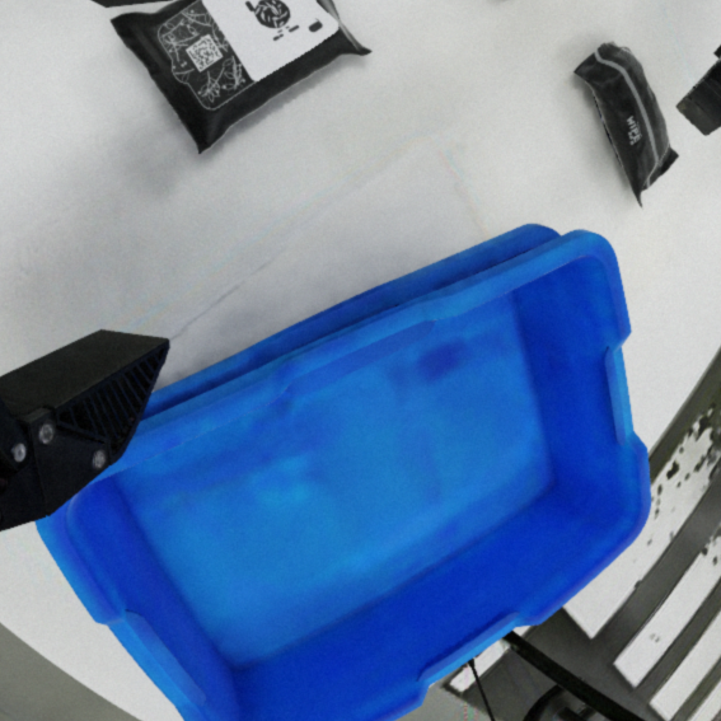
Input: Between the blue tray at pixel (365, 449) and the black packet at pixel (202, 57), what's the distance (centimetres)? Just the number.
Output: 24.0
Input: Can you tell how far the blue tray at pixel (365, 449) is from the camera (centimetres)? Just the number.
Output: 35.0
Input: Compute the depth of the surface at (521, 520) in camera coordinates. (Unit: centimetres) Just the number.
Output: 41.3
